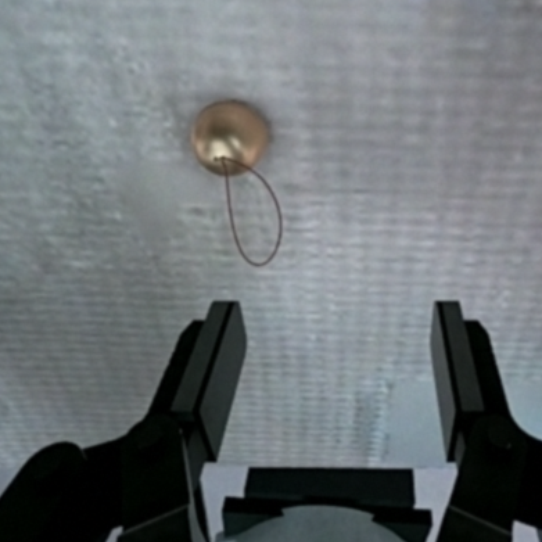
How far is pixel 262,133 beyond pixel 128,449 as seen from the camera?
a: 5.0 centimeters
b: 8.7 centimeters
b
Depth reading at pixel 477,391?
a: 11.0 centimeters
b: 5.0 centimeters
a
I need to know which of the small gold bell at 214,140 and pixel 114,514 is farther from the camera.
a: the small gold bell at 214,140
b: pixel 114,514
a
